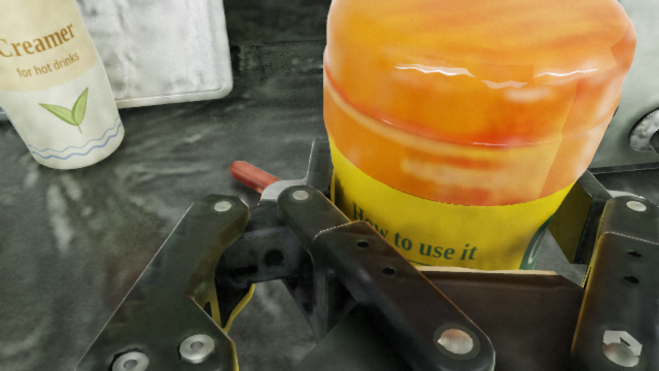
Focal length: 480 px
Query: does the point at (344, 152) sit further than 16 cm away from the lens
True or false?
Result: false
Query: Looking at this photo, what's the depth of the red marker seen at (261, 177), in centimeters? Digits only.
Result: 34.9
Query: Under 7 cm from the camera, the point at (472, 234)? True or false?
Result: false
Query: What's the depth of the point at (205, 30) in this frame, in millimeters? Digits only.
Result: 407
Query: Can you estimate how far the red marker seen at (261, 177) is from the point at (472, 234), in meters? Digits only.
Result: 0.247
